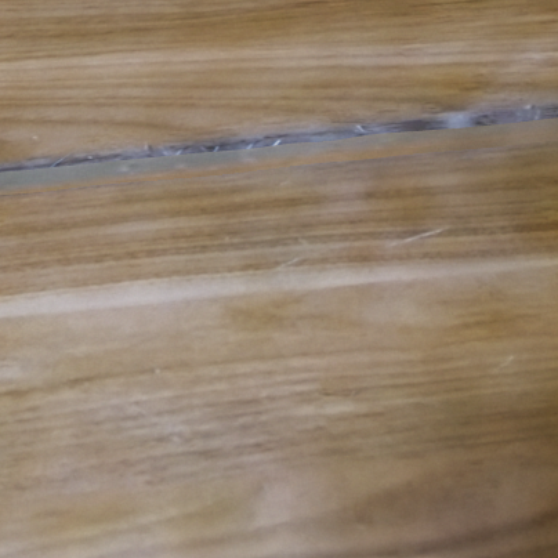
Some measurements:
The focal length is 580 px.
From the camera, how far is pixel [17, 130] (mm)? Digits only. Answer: 326
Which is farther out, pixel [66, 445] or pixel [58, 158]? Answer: pixel [58, 158]
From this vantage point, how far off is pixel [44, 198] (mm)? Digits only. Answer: 300
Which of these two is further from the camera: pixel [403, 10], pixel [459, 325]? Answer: pixel [403, 10]
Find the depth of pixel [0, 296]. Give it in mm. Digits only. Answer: 272
